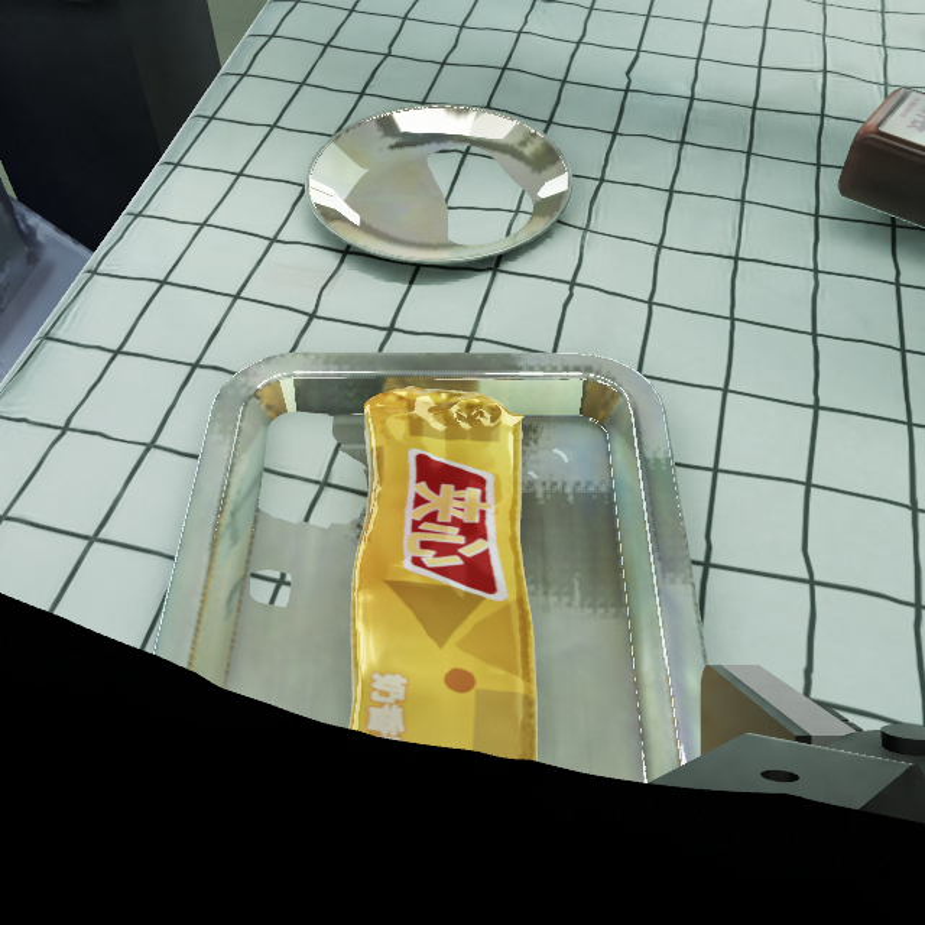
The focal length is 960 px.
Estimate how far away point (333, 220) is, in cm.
46.3
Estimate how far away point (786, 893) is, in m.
0.017
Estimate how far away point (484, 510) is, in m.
0.313
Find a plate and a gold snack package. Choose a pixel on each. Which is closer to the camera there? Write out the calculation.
Plate: pixel (402, 205), depth ≈ 48.4 cm
Gold snack package: pixel (422, 502), depth ≈ 31.4 cm
Depths: 31.4 < 48.4
Answer: gold snack package
